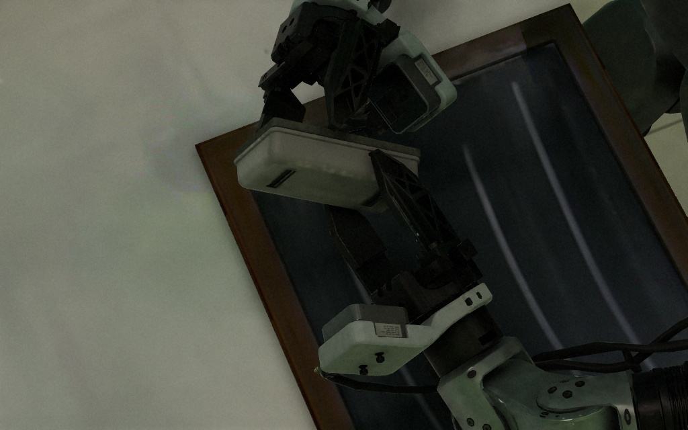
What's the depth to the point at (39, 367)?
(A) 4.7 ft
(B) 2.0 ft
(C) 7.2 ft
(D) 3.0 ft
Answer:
(A) 4.7 ft
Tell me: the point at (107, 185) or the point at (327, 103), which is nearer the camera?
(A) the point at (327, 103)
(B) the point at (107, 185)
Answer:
(A) the point at (327, 103)
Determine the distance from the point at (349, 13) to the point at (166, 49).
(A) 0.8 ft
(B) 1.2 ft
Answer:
(A) 0.8 ft
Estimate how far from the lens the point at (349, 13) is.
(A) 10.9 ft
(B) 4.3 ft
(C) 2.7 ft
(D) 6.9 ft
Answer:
(B) 4.3 ft
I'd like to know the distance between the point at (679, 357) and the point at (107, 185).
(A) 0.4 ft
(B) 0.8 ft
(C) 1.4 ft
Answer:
(C) 1.4 ft
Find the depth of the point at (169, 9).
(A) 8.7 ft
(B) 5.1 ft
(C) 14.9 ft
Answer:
(B) 5.1 ft
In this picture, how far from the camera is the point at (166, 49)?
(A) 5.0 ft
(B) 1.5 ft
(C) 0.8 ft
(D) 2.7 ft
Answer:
(A) 5.0 ft
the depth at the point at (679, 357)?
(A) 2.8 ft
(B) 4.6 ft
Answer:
(B) 4.6 ft
